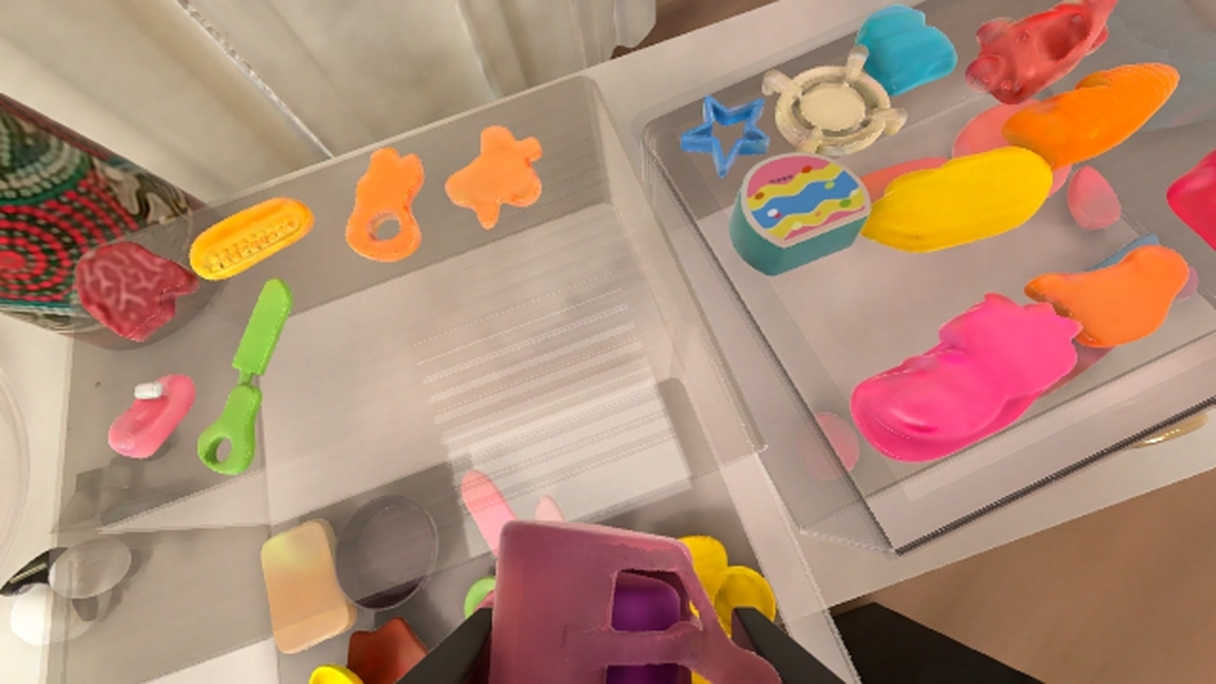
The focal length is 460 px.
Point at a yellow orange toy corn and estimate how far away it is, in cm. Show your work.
Location: (223, 247)
Edges: (192, 265), (307, 208)
Span in the image = sqrt((307 - 192)^2 + (265 - 208)^2) = 128 px
Actual span: about 6.7 cm
Distance from the camera = focal length * actual span / span in the image = 460 * 6.7 / 128 = 24.1 cm
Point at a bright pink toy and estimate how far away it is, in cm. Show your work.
Location: (977, 401)
Edges: (874, 446), (1059, 315)
Span in the image = sqrt((1059 - 874)^2 + (446 - 315)^2) = 227 px
Actual span: about 8.8 cm
Distance from the camera = focal length * actual span / span in the image = 460 * 8.8 / 227 = 17.8 cm
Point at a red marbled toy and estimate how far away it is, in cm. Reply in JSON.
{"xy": [126, 297], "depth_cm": 24.1}
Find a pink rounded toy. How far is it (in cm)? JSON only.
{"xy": [175, 394], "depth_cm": 21.9}
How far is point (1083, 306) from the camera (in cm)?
18.6
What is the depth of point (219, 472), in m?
0.208
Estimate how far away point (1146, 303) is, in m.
0.184
